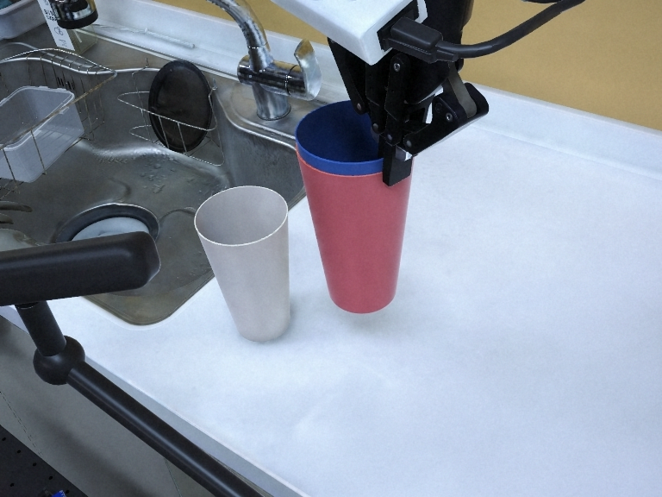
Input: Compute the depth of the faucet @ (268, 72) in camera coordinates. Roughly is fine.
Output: 107 cm.
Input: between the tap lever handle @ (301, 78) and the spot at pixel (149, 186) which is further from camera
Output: The spot at pixel (149, 186).
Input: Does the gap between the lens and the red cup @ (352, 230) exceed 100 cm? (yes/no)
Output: No.
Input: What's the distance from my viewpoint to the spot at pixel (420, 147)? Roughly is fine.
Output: 45 cm.
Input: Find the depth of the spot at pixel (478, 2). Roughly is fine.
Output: 95 cm.
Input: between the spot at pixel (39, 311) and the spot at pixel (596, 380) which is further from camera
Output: The spot at pixel (596, 380).
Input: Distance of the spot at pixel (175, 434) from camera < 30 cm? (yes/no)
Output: No.
